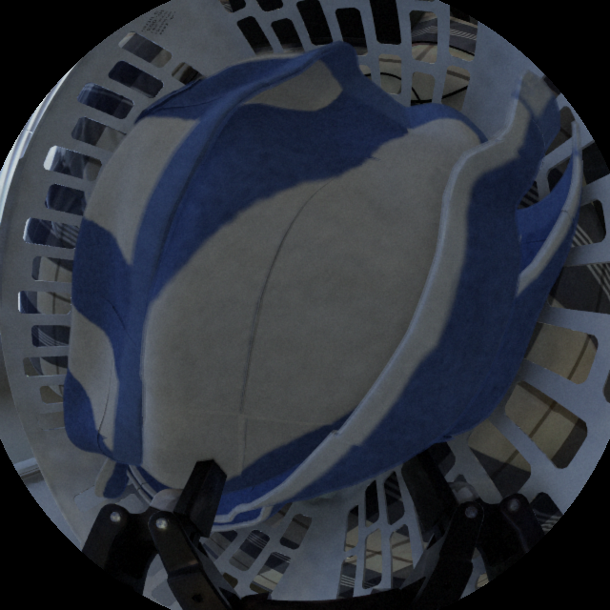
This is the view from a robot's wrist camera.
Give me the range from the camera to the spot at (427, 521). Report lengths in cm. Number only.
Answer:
5.2
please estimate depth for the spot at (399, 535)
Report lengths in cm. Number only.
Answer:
17.1
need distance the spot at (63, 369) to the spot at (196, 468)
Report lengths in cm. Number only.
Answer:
76.2
